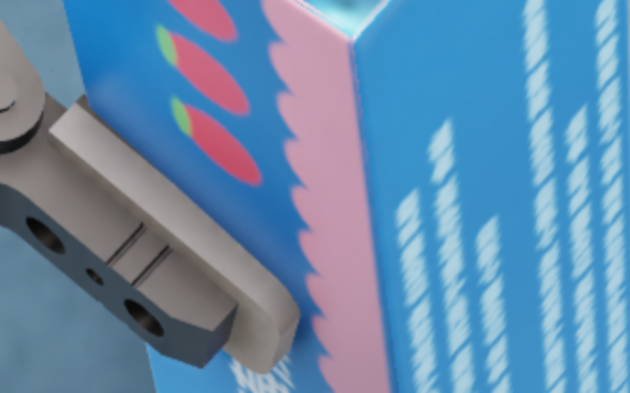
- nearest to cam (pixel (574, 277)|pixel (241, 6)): pixel (241, 6)
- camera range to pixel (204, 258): 54.1 centimeters
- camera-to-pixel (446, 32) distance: 48.9 centimeters
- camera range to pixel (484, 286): 54.2 centimeters
